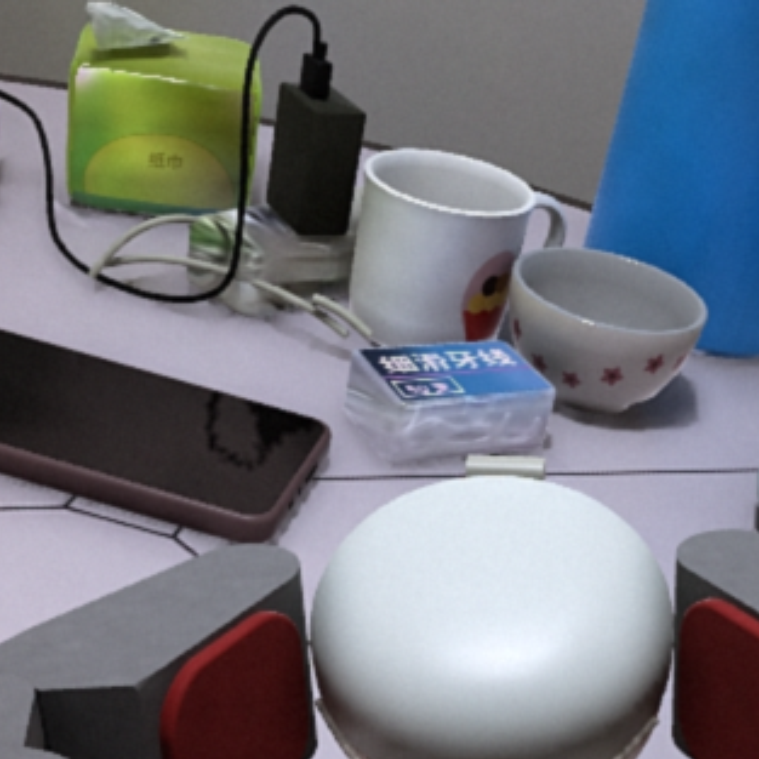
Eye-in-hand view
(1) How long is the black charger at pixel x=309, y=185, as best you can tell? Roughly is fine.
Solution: About 3 inches
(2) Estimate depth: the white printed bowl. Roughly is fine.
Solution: About 27 inches
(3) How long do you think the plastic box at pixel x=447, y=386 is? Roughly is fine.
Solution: About 4 inches
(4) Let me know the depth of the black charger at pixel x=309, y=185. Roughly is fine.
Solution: About 25 inches
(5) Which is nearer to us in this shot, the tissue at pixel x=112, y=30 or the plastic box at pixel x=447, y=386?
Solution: The plastic box
